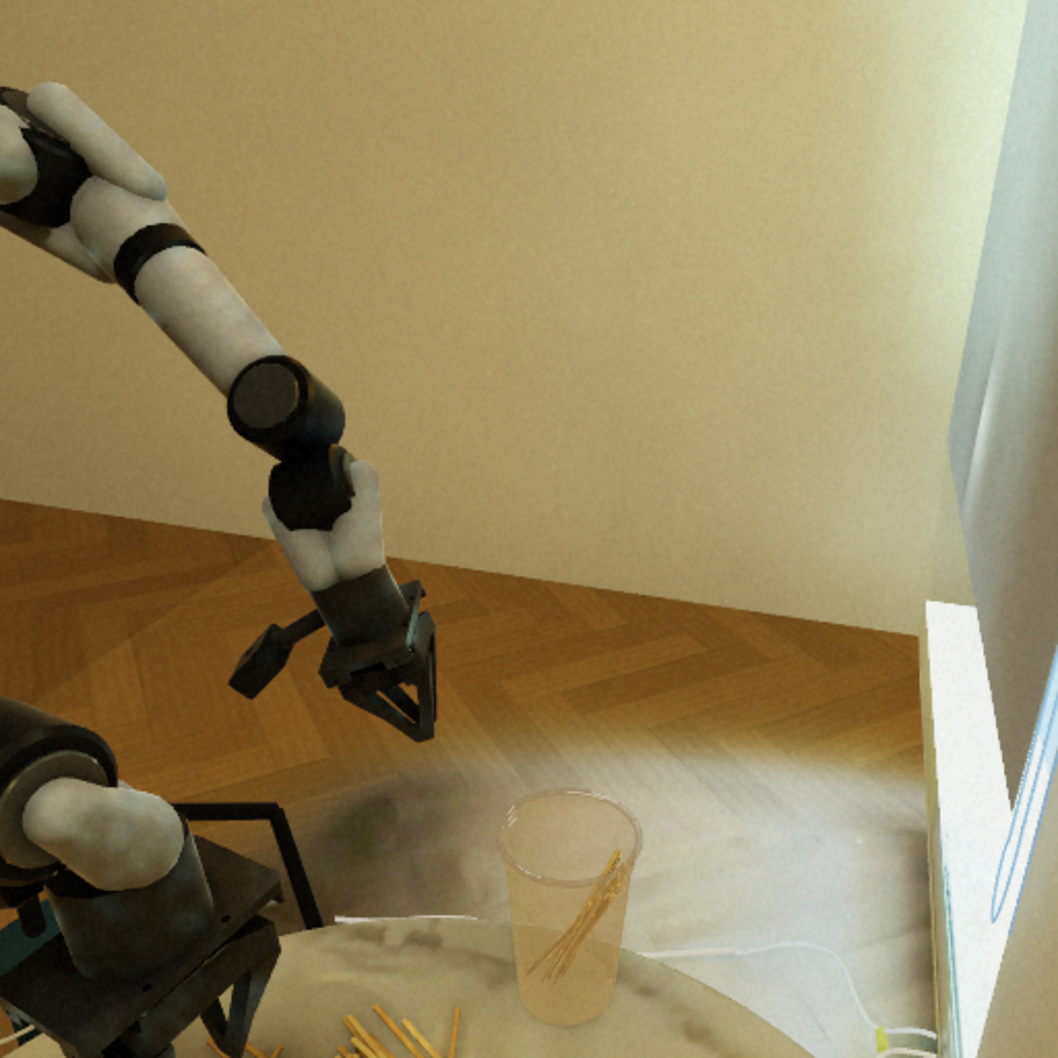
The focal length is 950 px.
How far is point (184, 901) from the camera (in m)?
0.39
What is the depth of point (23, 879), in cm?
33.2
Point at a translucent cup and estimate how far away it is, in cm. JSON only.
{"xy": [579, 945], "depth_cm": 68.7}
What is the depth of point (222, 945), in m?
0.42
